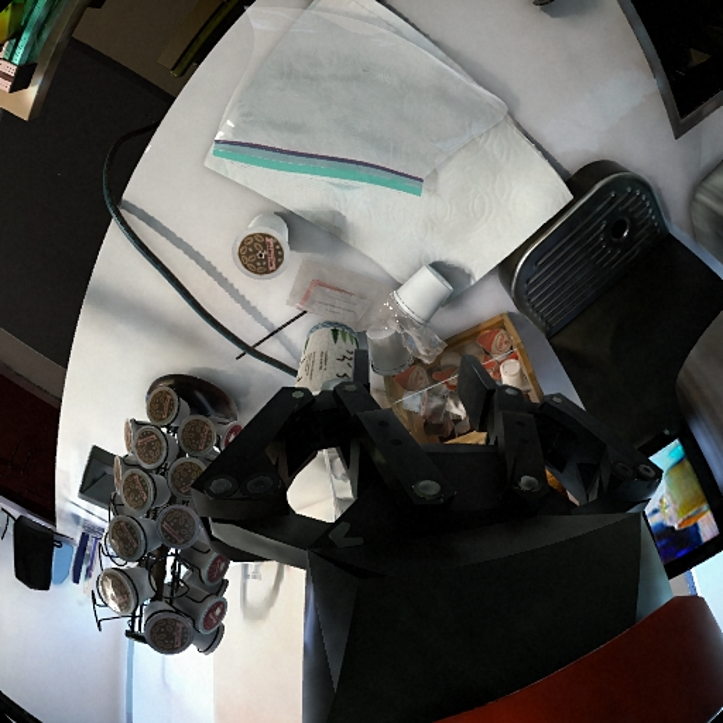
Prompt: Let me know how far beyond the zip bag located at 308,71 the small translucent packet located at 314,290 sits along the viewing direction. A rough figure will do.
Response: 6 in

Prompt: Less than 7 in between the lens and the coffee maker drip tray located at 559,283? Return a boolean.
Response: False

Prompt: Which object has the greater depth, point 511,270 or point 237,650?
Response: Point 237,650

Prompt: From the camera's viewpoint, is point 362,475 closer in than point 384,343? Return a boolean.
Response: True

